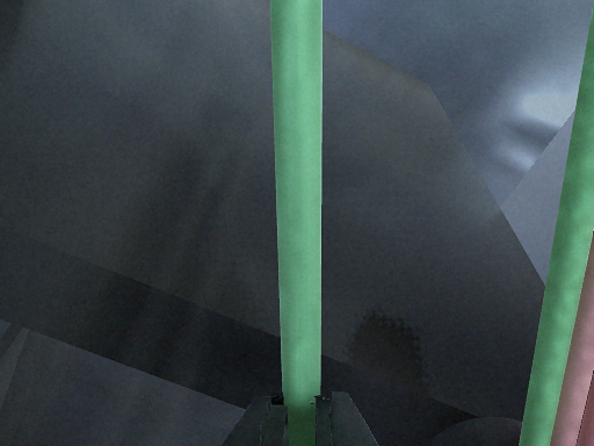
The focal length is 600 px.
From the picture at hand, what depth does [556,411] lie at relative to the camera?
12.2 cm

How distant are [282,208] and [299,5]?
0.082 feet

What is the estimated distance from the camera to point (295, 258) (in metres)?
0.08

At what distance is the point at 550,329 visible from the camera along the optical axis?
0.11 meters

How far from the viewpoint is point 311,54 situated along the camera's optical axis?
6.8cm

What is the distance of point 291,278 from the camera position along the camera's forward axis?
0.08 metres

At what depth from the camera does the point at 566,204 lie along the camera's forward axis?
99 millimetres

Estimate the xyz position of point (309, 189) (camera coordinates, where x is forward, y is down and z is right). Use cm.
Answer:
(7.5, -0.4, 0.2)

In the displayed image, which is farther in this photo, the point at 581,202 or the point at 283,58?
the point at 581,202

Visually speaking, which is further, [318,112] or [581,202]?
[581,202]

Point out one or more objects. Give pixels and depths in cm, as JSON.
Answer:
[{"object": "green rod", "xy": [304, 249], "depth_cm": 7.9}]

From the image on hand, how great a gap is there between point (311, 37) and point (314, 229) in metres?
0.02

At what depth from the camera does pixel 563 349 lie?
4.43 inches

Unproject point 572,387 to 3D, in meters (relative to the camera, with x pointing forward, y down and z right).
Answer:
(0.117, 0.032, 0.054)

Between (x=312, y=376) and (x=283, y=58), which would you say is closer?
(x=283, y=58)

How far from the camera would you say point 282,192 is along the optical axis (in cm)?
7.6
